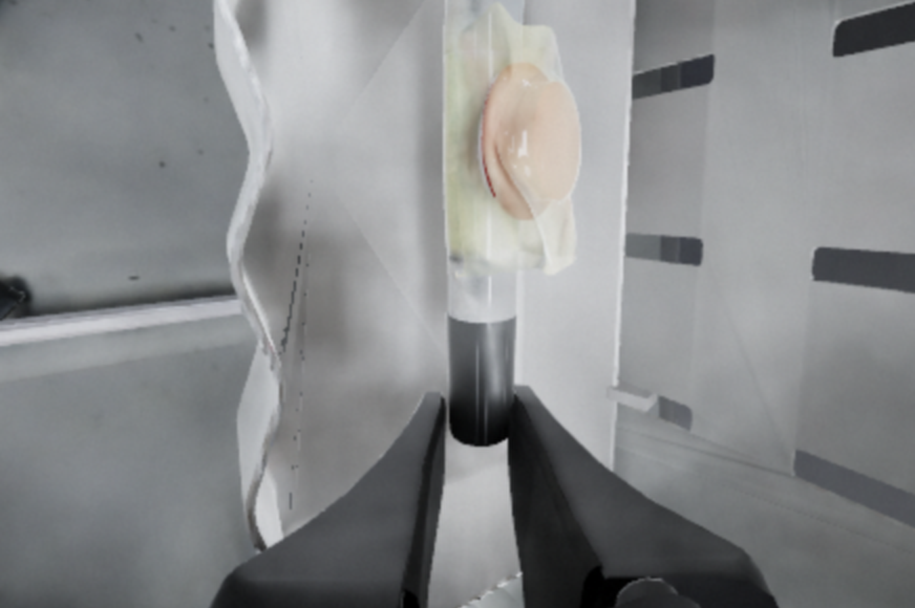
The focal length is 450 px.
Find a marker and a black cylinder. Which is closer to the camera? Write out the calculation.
Marker: at (494, 135), depth ≈ 7.4 cm
Black cylinder: at (471, 384), depth ≈ 9.8 cm
Compare the depths: 7.4 < 9.8
Closer to the camera: marker
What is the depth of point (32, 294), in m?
0.489
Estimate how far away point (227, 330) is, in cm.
60.4
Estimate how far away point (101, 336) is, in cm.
52.7
